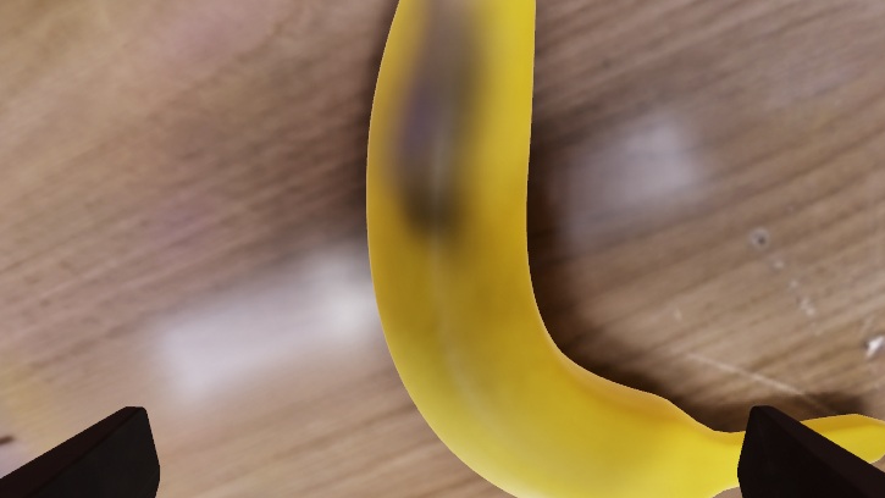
On which side, left or right, of the fingers is the surface at 71,377? Answer: Left.
How far would the fingers have to move in a straight line to touch the surface at 573,306? Answer: 9.1 cm.
What's the along-axis gap between the gripper tips and the surface at 71,377? Answer: 7.6 cm.
Operator question: is the surface at 873,376 on the right of the gripper? Reply YES or NO. Answer: YES.
How much does the wrist need to advance for the fingertips to be even with the surface at 873,376? Answer: 7.5 cm.
